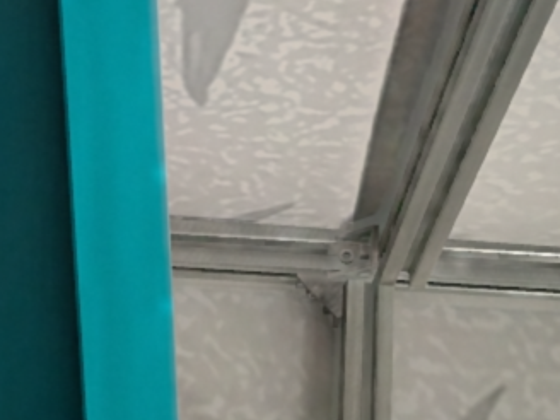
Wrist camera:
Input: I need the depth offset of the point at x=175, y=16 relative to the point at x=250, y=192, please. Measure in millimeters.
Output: Roughly -165 mm.
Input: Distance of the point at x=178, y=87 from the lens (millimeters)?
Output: Roughly 800 mm.
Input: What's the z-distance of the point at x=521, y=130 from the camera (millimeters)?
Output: Roughly 823 mm.
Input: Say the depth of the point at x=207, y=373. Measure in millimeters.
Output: Roughly 924 mm.
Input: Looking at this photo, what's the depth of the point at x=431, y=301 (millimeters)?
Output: Roughly 954 mm.
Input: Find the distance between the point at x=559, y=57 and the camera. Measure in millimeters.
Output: Roughly 757 mm.
